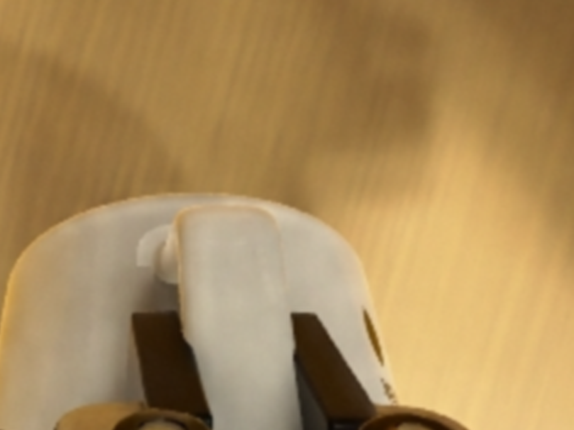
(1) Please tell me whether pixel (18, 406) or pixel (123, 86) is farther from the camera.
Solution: Pixel (123, 86)
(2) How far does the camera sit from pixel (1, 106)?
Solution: 29.0 cm
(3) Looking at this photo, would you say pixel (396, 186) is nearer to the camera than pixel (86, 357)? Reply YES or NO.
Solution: NO
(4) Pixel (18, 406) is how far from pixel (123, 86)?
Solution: 12.0 cm
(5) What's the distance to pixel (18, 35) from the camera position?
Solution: 29.0 cm
